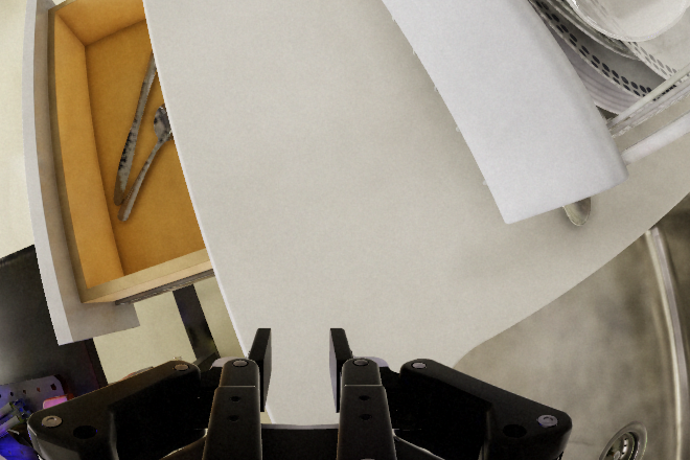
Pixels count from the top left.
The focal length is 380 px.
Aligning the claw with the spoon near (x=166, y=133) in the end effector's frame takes 6 inches left and 6 inches up.
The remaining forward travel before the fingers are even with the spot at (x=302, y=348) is 3 inches.
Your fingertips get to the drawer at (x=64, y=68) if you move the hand 12 inches left, 9 inches up and 9 inches forward.
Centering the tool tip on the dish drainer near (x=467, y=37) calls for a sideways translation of 4 inches right.
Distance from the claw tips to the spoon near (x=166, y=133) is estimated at 14 inches.
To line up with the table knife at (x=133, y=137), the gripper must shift left.
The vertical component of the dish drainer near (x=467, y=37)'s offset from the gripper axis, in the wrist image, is 6 inches up.
